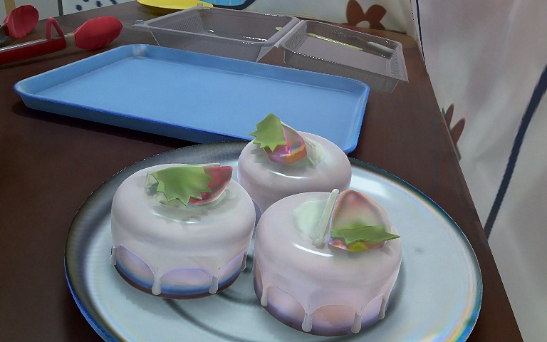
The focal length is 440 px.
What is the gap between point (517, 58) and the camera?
32.9 centimetres

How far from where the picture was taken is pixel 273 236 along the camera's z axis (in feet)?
0.620

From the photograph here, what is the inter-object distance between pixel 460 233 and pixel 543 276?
4.3cm

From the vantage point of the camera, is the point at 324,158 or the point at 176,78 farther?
the point at 176,78

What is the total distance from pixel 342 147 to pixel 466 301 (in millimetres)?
196

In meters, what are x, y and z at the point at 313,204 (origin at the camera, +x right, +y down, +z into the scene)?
(0.019, 0.016, 0.208)

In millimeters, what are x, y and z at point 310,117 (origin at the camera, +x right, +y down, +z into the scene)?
(36, -52, 429)

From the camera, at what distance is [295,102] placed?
46.2 centimetres

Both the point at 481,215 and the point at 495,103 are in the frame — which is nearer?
the point at 481,215

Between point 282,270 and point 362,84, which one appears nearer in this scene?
point 282,270

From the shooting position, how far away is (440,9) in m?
0.530

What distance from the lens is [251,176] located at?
0.796 ft

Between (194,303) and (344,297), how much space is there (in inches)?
2.67

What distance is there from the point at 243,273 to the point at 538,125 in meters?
0.214

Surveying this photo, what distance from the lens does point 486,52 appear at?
436 millimetres

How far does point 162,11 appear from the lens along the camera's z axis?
842 millimetres

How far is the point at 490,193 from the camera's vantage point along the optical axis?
12.89 inches
